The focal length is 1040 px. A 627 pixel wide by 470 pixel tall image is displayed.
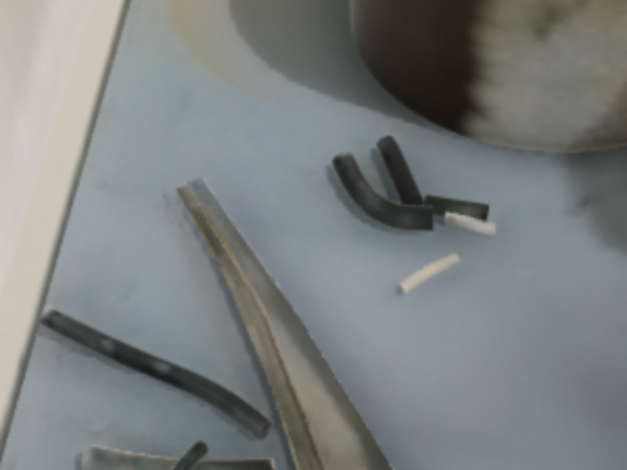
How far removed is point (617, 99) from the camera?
194mm

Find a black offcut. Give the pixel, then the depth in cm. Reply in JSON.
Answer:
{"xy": [212, 389], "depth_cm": 17.2}

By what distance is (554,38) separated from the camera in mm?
183

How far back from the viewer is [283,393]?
17.2 cm

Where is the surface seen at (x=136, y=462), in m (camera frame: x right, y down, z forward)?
(-0.028, 0.036, 0.164)

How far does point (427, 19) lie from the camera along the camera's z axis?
193 millimetres

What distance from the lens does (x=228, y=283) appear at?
0.614ft

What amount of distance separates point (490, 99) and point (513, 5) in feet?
0.077

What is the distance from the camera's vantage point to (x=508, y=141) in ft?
0.673

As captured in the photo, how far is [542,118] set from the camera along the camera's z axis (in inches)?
7.81

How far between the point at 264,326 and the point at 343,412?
23 millimetres

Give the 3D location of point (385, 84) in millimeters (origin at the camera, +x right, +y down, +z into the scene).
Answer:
(15, -32, 217)

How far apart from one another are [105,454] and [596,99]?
109 mm

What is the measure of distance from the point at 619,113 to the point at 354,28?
6.1 centimetres

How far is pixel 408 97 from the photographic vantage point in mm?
212
